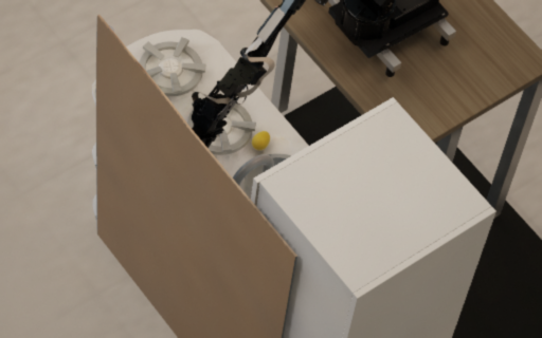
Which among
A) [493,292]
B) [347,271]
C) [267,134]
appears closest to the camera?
[347,271]

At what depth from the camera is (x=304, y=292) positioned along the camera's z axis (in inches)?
125.93

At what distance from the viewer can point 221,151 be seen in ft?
11.740

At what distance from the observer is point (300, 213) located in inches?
121.82

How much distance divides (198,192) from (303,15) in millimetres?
509

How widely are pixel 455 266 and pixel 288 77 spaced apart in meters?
1.038

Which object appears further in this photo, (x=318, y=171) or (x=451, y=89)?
(x=451, y=89)

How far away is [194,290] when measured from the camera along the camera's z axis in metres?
3.668

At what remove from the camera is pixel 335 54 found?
3631 mm

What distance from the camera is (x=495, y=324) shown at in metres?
3.987

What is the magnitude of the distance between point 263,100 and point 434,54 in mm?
355

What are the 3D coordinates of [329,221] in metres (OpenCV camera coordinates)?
(0.099, 0.089, 3.091)

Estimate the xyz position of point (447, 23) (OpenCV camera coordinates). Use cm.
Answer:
(35.0, -28.9, 363.3)

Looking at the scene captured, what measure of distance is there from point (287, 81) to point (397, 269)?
3.844ft

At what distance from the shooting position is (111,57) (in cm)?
340.4

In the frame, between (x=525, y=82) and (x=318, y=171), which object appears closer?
(x=318, y=171)

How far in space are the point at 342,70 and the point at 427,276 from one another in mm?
609

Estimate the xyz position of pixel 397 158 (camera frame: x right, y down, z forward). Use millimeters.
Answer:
(219, -17, 3171)

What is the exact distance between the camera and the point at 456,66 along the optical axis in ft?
11.939

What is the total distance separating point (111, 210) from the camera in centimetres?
386.4

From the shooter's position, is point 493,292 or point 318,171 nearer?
point 318,171

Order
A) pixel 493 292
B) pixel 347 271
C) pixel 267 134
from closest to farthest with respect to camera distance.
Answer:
1. pixel 347 271
2. pixel 267 134
3. pixel 493 292

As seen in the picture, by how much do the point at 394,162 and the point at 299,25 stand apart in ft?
1.931
